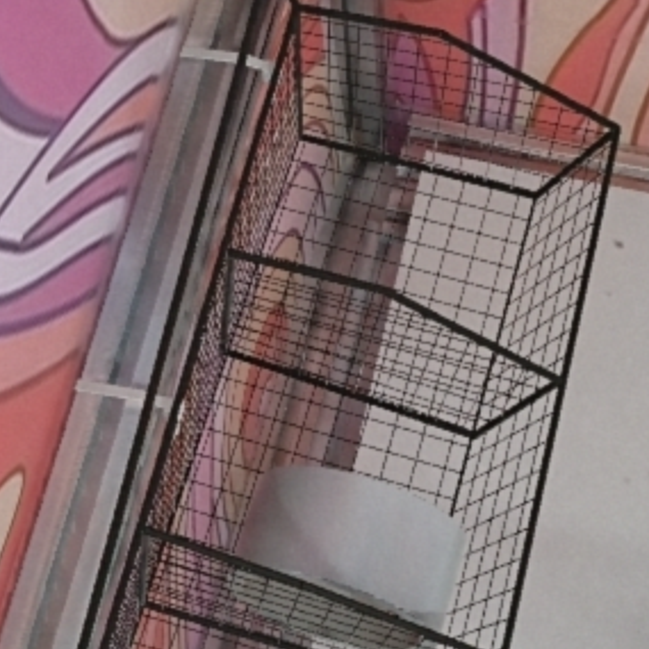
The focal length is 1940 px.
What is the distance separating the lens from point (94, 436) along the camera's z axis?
2.416ft

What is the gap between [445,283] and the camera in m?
1.172

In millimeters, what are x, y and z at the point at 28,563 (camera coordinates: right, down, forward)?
(-109, 88, 707)

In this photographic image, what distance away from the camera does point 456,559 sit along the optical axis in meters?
0.761

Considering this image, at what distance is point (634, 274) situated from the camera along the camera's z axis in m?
1.170

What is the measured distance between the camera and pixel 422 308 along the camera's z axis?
76.0 centimetres

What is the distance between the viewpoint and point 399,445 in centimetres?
112.8

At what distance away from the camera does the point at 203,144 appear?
78.2 centimetres

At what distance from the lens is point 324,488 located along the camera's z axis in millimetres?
743

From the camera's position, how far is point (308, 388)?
1.196 m
